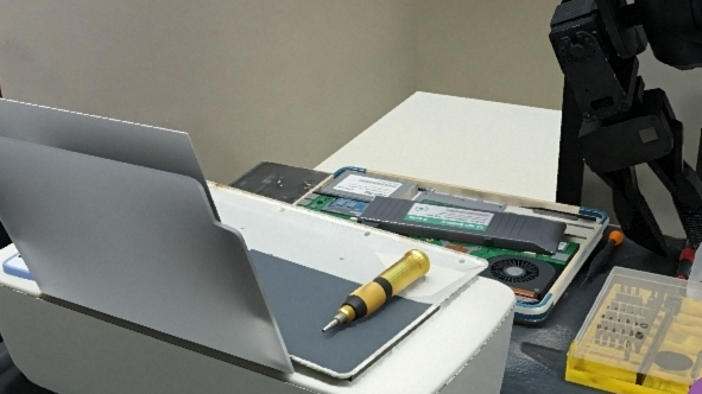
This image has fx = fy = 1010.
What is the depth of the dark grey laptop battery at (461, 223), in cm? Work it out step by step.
Real span ≈ 21.1 cm
Edges: (363, 210), (561, 238)
Apparent span = √((561 - 363)² + (238 - 210)²) = 200 px
Depth = focal length × real span / apparent span = 1010 × 21.1 / 200 = 106.6 cm
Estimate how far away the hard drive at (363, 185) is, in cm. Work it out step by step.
Real span ≈ 10.1 cm
Edges: (333, 180), (415, 195)
Apparent span = √((415 - 333)² + (195 - 180)²) = 83 px
Depth = focal length × real span / apparent span = 1010 × 10.1 / 83 = 122.9 cm
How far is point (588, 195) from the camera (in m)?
2.20
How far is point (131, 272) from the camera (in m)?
0.72
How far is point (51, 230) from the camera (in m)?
0.74
